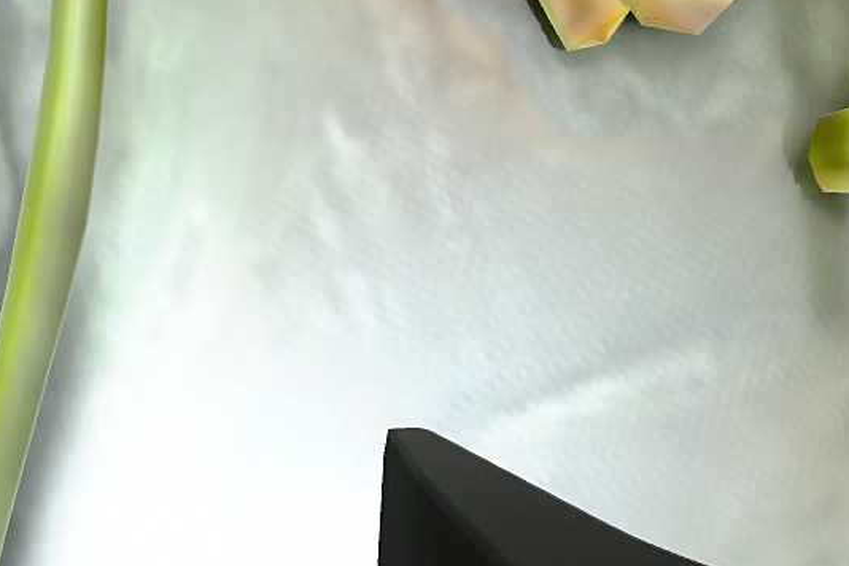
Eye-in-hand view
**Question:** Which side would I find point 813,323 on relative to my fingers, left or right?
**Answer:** right

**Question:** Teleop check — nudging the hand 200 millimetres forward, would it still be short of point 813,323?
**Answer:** Nope.

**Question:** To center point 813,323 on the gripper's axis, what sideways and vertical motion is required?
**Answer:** Right: 82 millimetres, then down: 24 millimetres.

